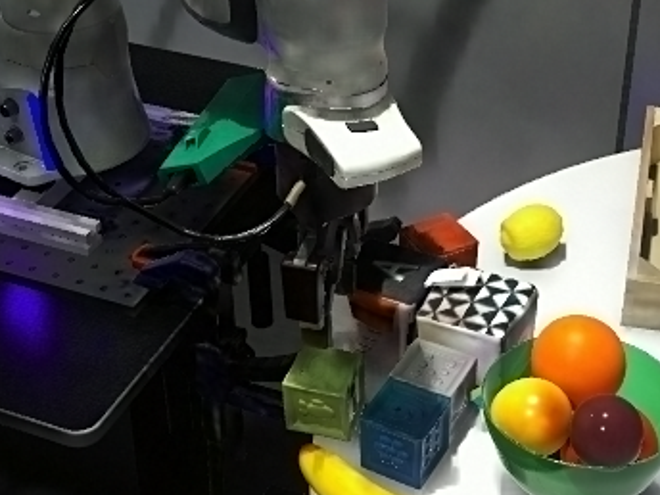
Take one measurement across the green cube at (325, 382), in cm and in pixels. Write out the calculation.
Physical span ≈ 7.3 cm
Opposite edges: (315, 435), (333, 347)
Apparent span = √((333 - 315)² + (435 - 347)²) = 90 px
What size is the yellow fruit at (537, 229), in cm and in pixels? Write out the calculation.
Physical span ≈ 5.9 cm
Opposite edges: (500, 242), (561, 221)
Apparent span = √((561 - 500)² + (242 - 221)²) = 65 px
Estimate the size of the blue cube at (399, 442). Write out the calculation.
Physical span ≈ 7.5 cm
Opposite edges: (385, 477), (421, 389)
Apparent span = √((421 - 385)² + (477 - 389)²) = 95 px
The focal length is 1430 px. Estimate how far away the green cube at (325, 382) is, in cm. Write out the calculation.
Distance = focal length × physical span / apparent span = 1430 × 7.3 / 90 = 116.0 cm
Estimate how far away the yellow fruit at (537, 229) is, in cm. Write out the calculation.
Distance = focal length × physical span / apparent span = 1430 × 5.9 / 65 = 129.8 cm
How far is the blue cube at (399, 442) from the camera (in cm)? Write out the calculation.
Distance = focal length × physical span / apparent span = 1430 × 7.5 / 95 = 112.9 cm
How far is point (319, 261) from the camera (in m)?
1.021
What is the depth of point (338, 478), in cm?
108.0
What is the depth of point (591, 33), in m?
2.142
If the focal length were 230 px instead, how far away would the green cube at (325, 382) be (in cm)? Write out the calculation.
Distance = focal length × physical span / apparent span = 230 × 7.3 / 90 = 18.7 cm
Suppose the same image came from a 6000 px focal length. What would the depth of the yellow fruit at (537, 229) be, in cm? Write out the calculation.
Distance = focal length × physical span / apparent span = 6000 × 5.9 / 65 = 544.6 cm
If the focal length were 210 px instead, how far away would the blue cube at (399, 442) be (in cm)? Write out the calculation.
Distance = focal length × physical span / apparent span = 210 × 7.5 / 95 = 16.6 cm
